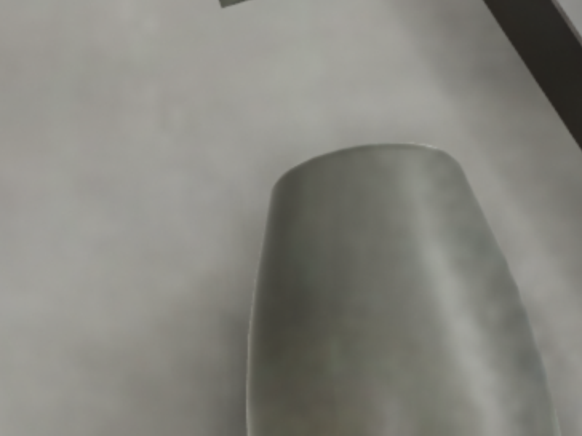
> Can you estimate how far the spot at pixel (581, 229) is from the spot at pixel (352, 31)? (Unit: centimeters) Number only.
4.8
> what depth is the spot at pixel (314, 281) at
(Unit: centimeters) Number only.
15.8
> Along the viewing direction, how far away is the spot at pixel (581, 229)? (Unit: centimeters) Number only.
21.4
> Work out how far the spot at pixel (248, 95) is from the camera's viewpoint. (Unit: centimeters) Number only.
20.9
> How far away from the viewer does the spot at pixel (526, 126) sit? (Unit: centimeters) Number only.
21.8
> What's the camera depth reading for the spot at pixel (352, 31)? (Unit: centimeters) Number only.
21.6
